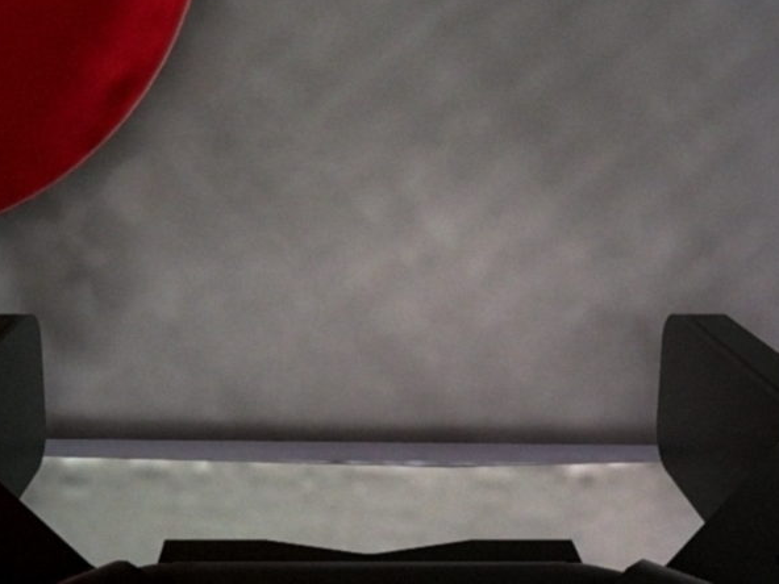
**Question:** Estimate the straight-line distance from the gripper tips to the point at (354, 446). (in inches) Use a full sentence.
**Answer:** The point at (354, 446) sits 0.7 inches from the gripper's fingertips.

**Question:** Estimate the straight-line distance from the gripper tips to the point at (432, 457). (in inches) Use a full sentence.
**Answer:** The point at (432, 457) sits 0.8 inches from the gripper's fingertips.

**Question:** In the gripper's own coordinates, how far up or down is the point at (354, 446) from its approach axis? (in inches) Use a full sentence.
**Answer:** In gripper coordinates, the vertical correction needed to align with the point at (354, 446) is 0.6 inches down.

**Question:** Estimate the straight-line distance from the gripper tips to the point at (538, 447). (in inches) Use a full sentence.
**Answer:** The point at (538, 447) sits 1.4 inches from the gripper's fingertips.

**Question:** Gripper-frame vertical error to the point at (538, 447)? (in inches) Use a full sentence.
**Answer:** The TCP, moving up or down in the gripper's own frame to center on the point at (538, 447), needs to go 0.6 inches down.

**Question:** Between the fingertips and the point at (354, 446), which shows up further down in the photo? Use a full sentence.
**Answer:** In the photo, the point at (354, 446) appears further down.

